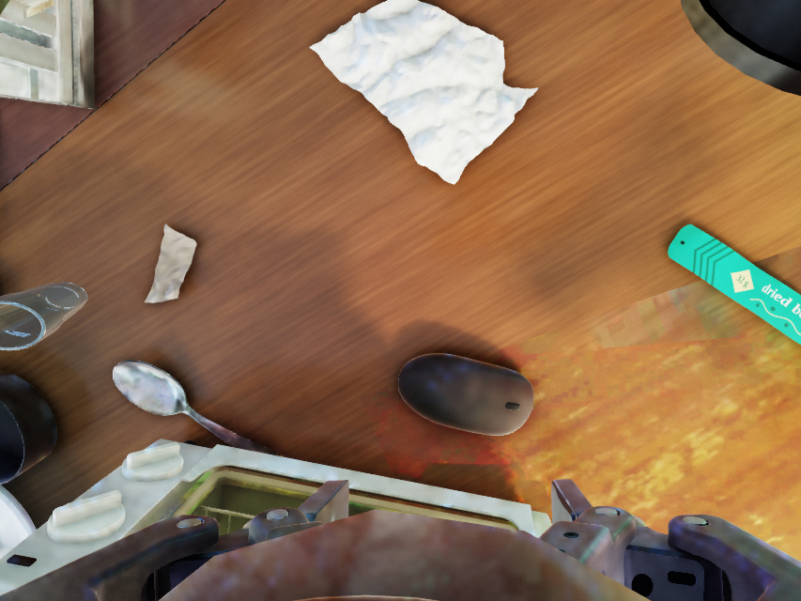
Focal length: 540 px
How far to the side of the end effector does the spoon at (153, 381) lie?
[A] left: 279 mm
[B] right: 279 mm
[A] left: 279 mm

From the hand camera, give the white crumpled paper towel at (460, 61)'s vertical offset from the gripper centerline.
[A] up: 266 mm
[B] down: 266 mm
[A] up: 266 mm

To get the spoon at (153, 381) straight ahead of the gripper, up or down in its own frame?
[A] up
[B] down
[A] up

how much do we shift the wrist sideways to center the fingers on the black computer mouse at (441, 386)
Left: 18 mm

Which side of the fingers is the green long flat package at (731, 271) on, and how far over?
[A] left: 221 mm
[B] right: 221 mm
[B] right: 221 mm

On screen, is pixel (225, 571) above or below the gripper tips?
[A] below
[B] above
[A] below

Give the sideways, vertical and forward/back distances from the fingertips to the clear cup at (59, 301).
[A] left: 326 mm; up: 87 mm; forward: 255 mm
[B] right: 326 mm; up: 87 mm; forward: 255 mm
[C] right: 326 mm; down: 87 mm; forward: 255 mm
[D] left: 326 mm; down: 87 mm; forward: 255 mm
[A] left: 326 mm; up: 87 mm; forward: 255 mm

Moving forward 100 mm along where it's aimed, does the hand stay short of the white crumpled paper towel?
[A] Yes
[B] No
[A] Yes

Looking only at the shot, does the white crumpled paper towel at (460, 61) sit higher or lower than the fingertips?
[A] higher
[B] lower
[A] higher

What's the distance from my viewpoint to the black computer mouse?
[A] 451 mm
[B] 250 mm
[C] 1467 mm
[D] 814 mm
[A] 451 mm

